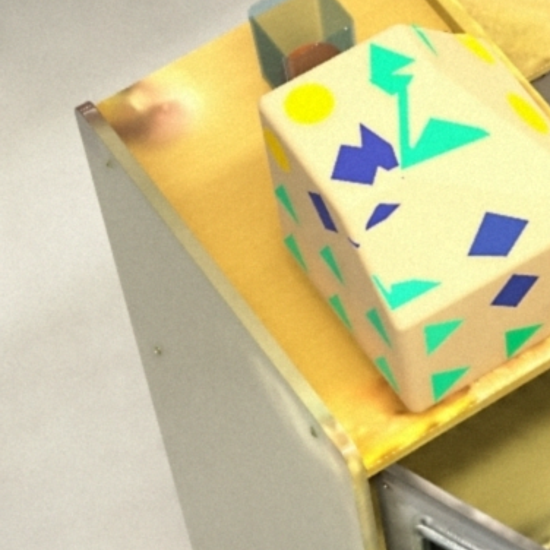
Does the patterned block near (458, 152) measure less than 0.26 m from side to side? Yes.
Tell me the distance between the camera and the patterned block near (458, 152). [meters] Approximately 2.12 m.
